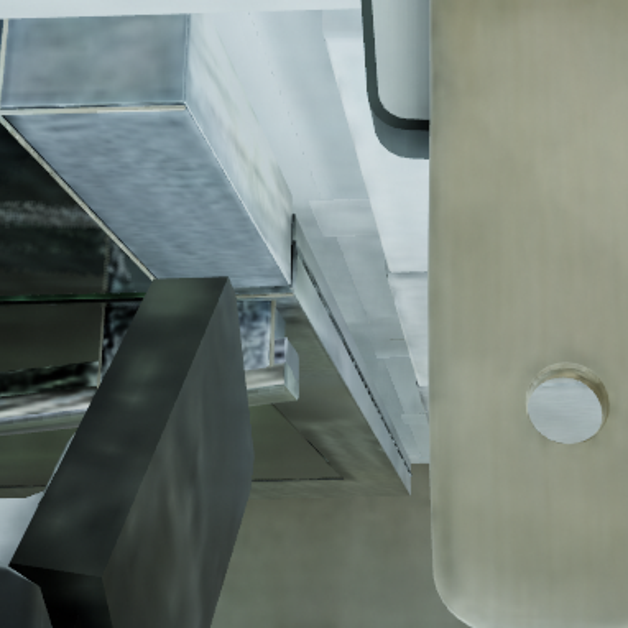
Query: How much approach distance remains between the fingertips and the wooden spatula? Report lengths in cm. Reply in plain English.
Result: It's 1.1 cm.
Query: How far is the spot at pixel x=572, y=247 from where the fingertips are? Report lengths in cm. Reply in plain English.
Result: The gap is 1.6 cm.
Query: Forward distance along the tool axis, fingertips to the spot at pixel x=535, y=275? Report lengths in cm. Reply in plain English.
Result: About 1.1 cm along the axis.
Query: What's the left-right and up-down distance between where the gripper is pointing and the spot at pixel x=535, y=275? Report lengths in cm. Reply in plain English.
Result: Slide 0.3 cm right and 0.3 cm up.
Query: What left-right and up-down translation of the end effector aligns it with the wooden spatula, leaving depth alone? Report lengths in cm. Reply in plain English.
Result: Just 0.9 cm right and 0.4 cm up.
